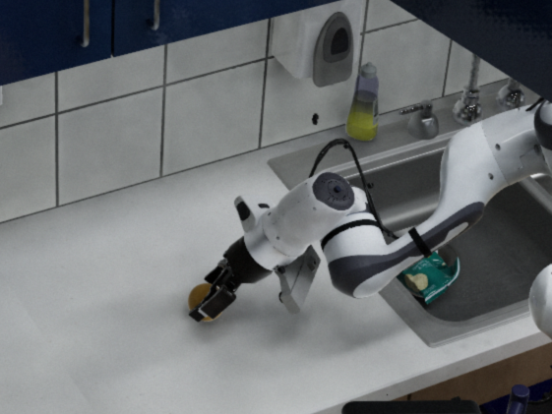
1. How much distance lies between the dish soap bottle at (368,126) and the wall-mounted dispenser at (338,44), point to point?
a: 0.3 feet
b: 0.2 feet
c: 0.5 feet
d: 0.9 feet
d
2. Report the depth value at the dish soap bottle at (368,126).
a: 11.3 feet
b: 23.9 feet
a
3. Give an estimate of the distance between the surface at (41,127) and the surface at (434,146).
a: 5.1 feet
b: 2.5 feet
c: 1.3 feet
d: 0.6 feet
b
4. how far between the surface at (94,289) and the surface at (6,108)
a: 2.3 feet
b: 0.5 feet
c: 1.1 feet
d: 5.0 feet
c
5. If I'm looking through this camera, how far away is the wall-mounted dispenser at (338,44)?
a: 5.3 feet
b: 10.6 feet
b
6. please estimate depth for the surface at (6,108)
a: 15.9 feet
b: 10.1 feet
b
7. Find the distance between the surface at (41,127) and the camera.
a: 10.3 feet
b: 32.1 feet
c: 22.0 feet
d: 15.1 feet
a
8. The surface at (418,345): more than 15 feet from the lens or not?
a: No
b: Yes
a
